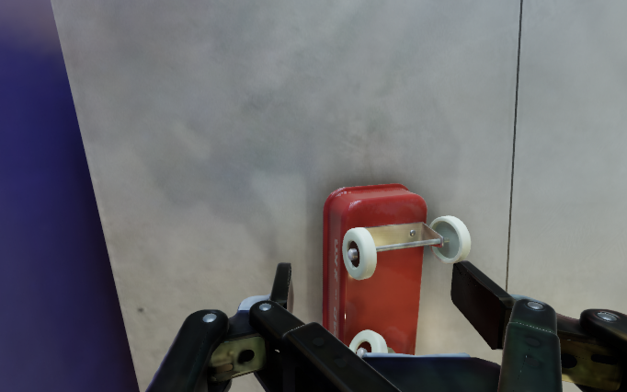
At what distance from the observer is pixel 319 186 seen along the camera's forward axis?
16.5cm

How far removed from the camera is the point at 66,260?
176mm

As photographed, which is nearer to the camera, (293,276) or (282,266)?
(282,266)

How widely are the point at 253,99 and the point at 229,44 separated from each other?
0.092 feet

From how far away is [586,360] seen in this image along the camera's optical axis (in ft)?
0.337

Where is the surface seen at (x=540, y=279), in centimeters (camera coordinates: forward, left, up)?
(17.8, -12.4, -4.6)

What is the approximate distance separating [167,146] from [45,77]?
0.094 m

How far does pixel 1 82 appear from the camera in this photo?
0.148 metres

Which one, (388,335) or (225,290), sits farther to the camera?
(225,290)

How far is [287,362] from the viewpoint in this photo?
3.46 inches

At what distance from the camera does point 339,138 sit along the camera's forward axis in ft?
0.526

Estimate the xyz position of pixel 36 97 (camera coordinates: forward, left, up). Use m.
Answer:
(0.168, 0.157, 0.056)

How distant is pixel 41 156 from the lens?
16.7 centimetres

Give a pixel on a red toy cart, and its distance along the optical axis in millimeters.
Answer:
[354,311], 146 millimeters

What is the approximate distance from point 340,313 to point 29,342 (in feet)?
0.510

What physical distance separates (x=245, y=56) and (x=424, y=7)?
0.087 meters

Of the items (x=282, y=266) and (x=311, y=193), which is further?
(x=311, y=193)

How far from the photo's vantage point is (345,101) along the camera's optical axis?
0.157 metres
